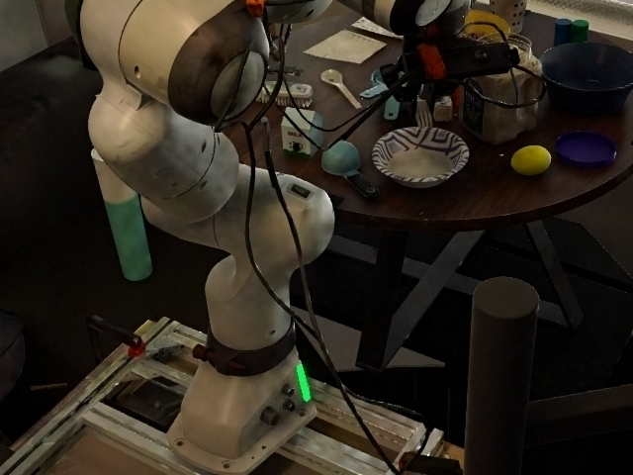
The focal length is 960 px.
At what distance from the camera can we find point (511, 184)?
1.457 meters

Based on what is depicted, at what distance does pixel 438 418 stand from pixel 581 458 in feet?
1.519

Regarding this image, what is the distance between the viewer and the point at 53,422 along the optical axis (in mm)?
1405

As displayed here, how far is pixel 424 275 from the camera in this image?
1955mm

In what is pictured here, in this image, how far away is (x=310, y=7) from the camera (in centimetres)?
98.3

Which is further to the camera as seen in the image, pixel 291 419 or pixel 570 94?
pixel 570 94

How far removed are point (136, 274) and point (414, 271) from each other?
84.3 centimetres

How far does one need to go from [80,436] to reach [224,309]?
14.06 inches

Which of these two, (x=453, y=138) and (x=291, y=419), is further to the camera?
(x=453, y=138)

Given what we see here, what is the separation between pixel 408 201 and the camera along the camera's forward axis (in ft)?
4.722

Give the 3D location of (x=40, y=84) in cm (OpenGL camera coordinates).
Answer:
(-73.7, 40.7, -255.8)

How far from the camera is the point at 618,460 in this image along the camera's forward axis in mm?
2359

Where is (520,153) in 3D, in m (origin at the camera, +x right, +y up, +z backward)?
(0.309, 0.126, -1.449)

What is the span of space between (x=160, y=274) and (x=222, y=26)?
1.718m

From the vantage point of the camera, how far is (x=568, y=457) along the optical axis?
2377mm

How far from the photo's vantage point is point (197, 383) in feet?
4.303

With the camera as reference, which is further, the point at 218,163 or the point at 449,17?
the point at 449,17
